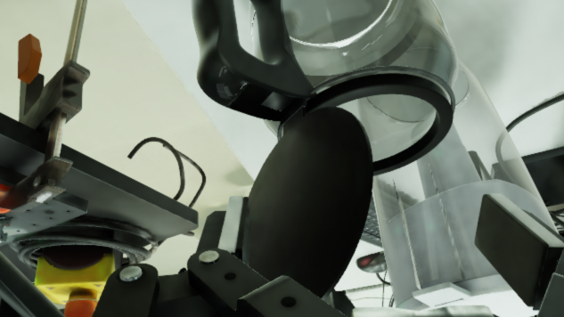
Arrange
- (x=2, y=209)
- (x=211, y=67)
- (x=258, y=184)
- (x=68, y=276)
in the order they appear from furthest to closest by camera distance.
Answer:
(x=68, y=276) → (x=2, y=209) → (x=258, y=184) → (x=211, y=67)

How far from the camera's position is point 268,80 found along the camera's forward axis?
246mm

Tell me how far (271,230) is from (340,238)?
0.198ft

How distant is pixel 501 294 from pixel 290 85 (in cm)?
21.4

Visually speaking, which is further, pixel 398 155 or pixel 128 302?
pixel 398 155

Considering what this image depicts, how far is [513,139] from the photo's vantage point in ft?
2.10

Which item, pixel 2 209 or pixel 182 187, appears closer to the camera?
pixel 2 209

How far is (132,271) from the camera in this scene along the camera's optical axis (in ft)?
0.34

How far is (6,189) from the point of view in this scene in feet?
1.22

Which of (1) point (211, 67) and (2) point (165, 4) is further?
(2) point (165, 4)

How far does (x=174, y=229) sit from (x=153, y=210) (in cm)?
6.1

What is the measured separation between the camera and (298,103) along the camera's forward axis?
0.861ft

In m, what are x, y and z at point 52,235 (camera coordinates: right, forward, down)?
(-0.249, 0.460, 0.083)

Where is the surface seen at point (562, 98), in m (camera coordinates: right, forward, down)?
(0.360, 0.545, -0.077)

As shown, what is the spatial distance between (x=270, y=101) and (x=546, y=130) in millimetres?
535

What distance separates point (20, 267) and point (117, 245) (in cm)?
20.7

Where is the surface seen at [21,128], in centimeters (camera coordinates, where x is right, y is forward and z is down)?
(-21.5, 35.1, -2.5)

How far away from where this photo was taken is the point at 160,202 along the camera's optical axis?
0.48 m

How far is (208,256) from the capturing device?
0.358 ft

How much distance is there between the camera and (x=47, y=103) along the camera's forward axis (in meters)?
0.38

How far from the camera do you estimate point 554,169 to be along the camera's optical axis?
2.341 ft

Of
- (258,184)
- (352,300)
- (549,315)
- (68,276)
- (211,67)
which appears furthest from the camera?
(352,300)

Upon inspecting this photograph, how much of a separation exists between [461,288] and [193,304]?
258mm
